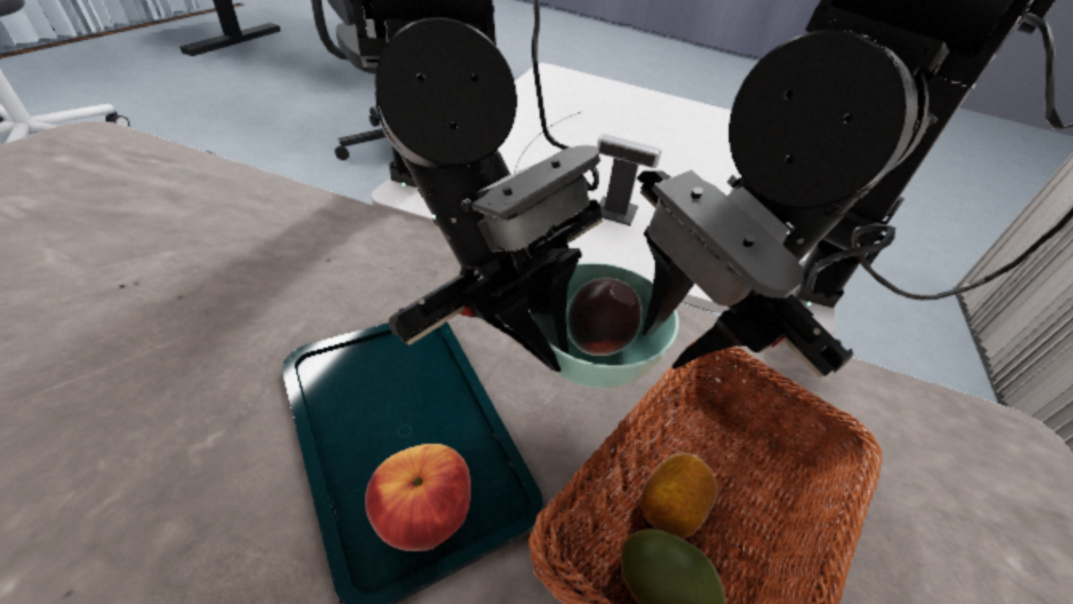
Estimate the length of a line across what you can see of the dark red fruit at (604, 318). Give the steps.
Physical size ≈ 6.3 cm
Endpoints: (604, 278), (604, 355)
Size in the image = 355 - 278 = 77 px
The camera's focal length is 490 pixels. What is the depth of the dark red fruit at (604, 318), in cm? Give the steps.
Depth = focal length · physical size / size in the image = 490 · 6.3 / 77 = 40.1 cm
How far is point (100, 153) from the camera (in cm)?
69.2
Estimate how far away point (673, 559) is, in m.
0.350
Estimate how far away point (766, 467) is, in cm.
47.7
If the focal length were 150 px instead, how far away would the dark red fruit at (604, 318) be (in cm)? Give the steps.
Depth = focal length · physical size / size in the image = 150 · 6.3 / 77 = 12.3 cm
